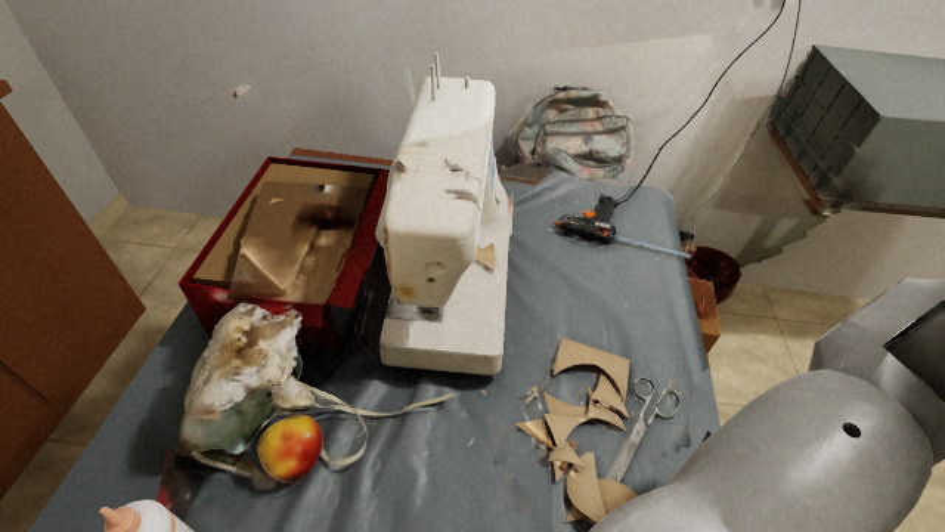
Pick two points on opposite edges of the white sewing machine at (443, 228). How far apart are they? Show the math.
Actual span ≈ 41.4 cm
Opposite edges: (433, 369), (455, 78)
Span in the image = √((455 − 433)² + (369 − 78)²) = 292 px
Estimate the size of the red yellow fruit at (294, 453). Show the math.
Actual span ≈ 7.0 cm
Opposite edges: (278, 421), (305, 475)
Span in the image = √((305 − 278)² + (475 − 421)²) = 60 px
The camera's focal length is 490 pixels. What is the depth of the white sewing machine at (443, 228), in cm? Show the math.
Distance from the camera = focal length × actual span ÷ span in the image = 490 × 41.4 ÷ 292 = 69.5 cm
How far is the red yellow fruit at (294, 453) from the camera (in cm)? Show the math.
Distance from the camera = focal length × actual span ÷ span in the image = 490 × 7.0 ÷ 60 = 57.2 cm
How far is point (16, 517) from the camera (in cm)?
130.2
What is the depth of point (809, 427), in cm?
31.0
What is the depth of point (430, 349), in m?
0.642
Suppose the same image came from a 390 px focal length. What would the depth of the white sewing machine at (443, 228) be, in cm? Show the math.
Distance from the camera = focal length × actual span ÷ span in the image = 390 × 41.4 ÷ 292 = 55.3 cm
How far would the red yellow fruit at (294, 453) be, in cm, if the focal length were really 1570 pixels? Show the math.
Distance from the camera = focal length × actual span ÷ span in the image = 1570 × 7.0 ÷ 60 = 183.2 cm
